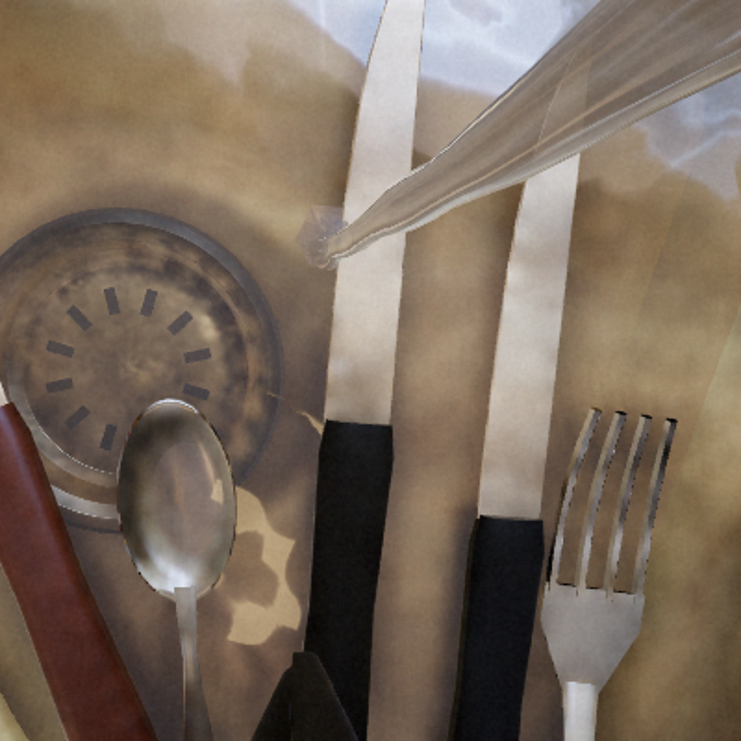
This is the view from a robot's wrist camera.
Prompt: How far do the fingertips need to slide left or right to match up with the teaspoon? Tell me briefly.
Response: For the teaspoon: 0.036 metres left.

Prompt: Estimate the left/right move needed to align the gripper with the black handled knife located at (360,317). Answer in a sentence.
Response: It's 0.012 metres right.

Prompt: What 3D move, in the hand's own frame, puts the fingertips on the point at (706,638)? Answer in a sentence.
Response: The hand-frame displacement from the fingertips to the point at (706,638) is 0.088 metres right, 0.037 metres down and 0.055 metres forward.

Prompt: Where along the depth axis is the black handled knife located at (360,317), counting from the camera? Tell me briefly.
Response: Estimated at 0.165 metres.

